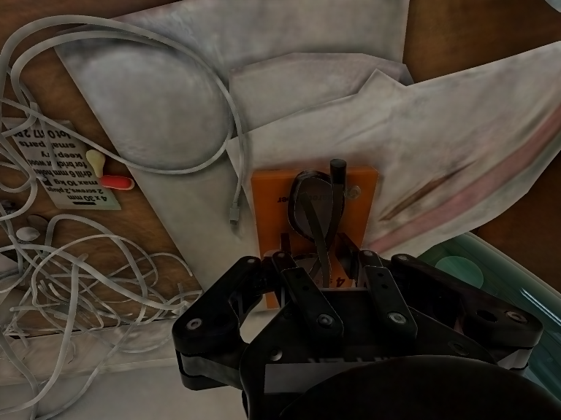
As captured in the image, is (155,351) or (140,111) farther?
(155,351)

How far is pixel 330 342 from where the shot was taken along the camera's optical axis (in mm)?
63

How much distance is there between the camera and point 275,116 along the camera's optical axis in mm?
139

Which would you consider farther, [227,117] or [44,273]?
[44,273]

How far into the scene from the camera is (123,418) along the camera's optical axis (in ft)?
0.715

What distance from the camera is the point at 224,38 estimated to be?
118mm

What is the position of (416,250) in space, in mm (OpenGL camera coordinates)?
(130, -39, -187)

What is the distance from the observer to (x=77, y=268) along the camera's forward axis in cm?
18.0

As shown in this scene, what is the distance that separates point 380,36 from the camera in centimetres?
12.0

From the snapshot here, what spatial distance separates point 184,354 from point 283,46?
16.6cm

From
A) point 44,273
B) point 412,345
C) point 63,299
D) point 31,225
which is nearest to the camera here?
point 412,345

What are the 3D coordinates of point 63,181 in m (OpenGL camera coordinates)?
(-0.190, 0.025, -0.171)

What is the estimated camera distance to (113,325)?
29.8cm

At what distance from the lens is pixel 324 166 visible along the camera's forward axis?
0.516 feet

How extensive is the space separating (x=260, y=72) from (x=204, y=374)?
0.520 feet

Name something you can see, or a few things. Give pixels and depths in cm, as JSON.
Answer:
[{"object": "ear plug", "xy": [95, 155], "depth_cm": 15.5}, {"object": "tangled white cables", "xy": [10, 45], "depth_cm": 10.7}, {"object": "sunglasses", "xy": [320, 195], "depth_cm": 14.0}]

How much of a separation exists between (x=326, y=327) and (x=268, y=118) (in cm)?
13.0
